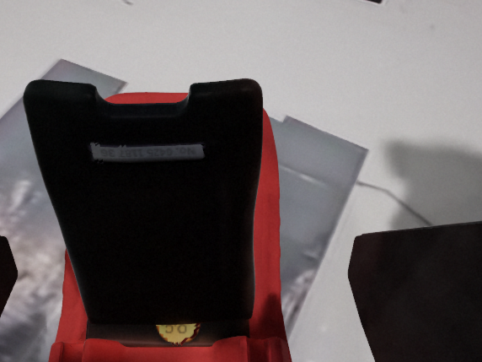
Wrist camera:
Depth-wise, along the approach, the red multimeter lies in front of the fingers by 0.011m.
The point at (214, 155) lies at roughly 0.106m from the camera.
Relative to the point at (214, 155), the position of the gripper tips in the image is lower.
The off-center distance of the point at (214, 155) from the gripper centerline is 0.007m right.
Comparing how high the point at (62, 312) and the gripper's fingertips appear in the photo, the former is lower.
